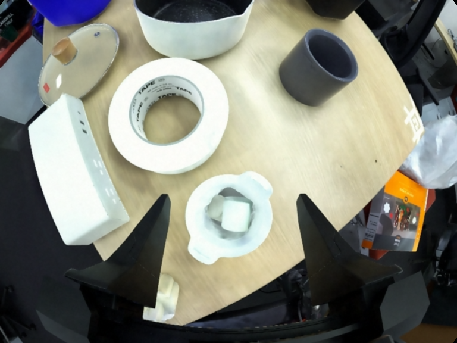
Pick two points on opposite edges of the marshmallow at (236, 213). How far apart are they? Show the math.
Real size ≈ 2.8 cm
Edges: (222, 212), (251, 215)
Size in the image = √((251 − 222)² + (215 − 212)²) = 29 px
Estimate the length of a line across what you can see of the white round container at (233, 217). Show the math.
Real size ≈ 7.7 cm
Edges: (185, 221), (272, 214)
Size in the image = √((272 − 185)² + (221 − 214)²) = 87 px
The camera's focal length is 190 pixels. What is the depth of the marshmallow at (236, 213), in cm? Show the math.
Depth = focal length × real size / size in the image = 190 × 2.8 / 29 = 18.3 cm
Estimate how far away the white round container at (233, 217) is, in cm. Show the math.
Depth = focal length × real size / size in the image = 190 × 7.7 / 87 = 16.8 cm
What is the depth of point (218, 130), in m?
0.195
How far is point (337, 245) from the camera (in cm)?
8.5
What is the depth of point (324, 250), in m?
0.088
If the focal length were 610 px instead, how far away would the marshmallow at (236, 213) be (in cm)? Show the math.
Depth = focal length × real size / size in the image = 610 × 2.8 / 29 = 58.9 cm
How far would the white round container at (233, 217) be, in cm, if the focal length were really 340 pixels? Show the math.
Depth = focal length × real size / size in the image = 340 × 7.7 / 87 = 30.1 cm
